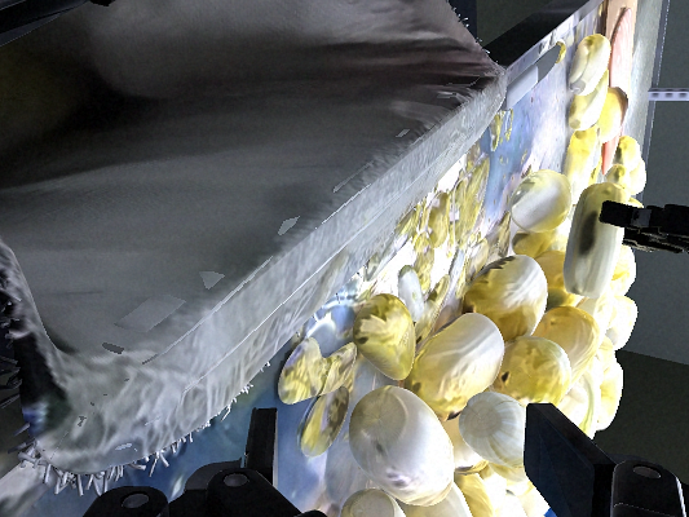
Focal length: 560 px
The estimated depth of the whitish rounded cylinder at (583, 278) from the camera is 0.55 m.
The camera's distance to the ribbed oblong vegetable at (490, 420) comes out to 0.48 m.
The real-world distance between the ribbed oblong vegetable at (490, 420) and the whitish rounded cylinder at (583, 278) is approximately 0.18 m.
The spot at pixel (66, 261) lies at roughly 0.31 m from the camera.
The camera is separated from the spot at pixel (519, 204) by 0.71 m.
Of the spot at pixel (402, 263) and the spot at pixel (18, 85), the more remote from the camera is the spot at pixel (18, 85).
